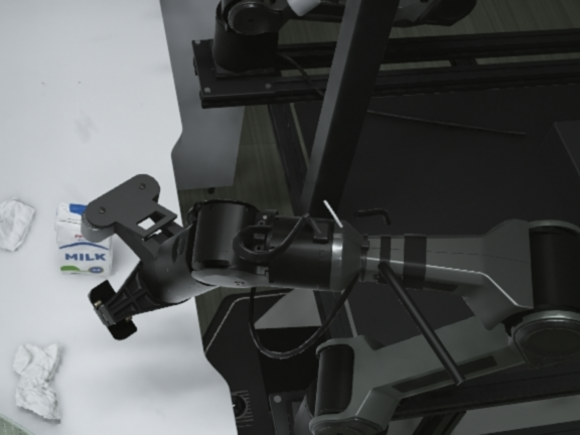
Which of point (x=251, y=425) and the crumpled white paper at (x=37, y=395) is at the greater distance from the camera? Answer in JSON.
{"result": "point (x=251, y=425)"}

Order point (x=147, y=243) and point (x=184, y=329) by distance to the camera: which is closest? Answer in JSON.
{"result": "point (x=147, y=243)"}

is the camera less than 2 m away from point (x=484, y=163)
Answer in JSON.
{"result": true}

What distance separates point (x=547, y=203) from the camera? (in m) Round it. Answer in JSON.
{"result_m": 1.3}

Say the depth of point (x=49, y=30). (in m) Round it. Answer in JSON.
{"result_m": 1.3}

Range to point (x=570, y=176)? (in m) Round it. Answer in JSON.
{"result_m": 1.3}

